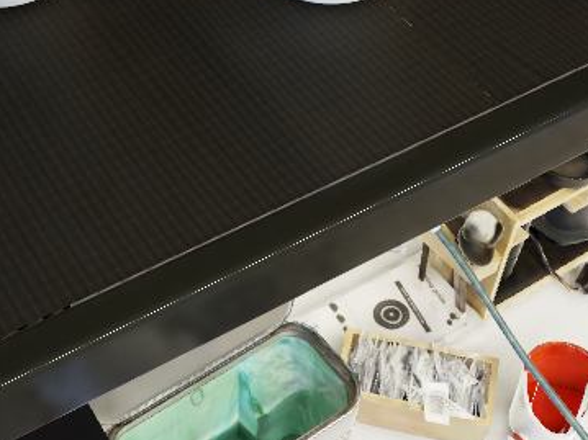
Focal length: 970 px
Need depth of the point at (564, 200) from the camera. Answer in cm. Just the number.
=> 111.4
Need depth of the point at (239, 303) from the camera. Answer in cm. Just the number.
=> 47.0
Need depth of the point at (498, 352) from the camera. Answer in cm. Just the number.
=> 120.2
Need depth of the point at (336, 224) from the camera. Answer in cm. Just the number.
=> 47.4
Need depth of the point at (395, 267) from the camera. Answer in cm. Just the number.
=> 127.9
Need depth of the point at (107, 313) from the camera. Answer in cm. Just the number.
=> 43.2
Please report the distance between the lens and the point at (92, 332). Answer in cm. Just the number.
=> 42.5
